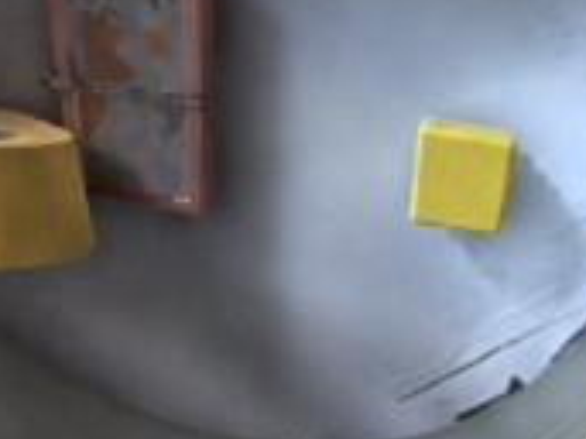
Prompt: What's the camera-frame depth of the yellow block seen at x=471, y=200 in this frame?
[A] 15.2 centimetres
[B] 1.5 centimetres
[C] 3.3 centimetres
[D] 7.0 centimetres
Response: A

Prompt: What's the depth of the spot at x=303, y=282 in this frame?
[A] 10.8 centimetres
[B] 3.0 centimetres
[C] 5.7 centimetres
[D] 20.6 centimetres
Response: D

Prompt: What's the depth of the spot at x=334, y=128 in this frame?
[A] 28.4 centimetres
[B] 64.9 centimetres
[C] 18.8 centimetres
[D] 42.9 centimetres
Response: C

